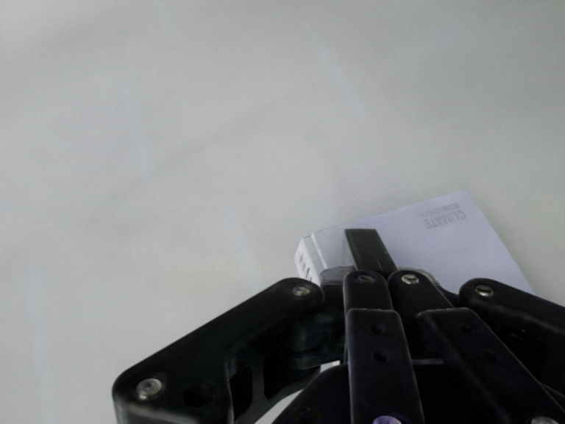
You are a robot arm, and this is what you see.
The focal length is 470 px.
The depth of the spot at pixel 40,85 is 0.27 m.
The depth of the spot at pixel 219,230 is 0.22 m.
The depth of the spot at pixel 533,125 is 0.26 m.
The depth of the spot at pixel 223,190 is 0.24 m.
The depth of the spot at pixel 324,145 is 0.25 m.
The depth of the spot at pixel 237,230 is 0.22 m.
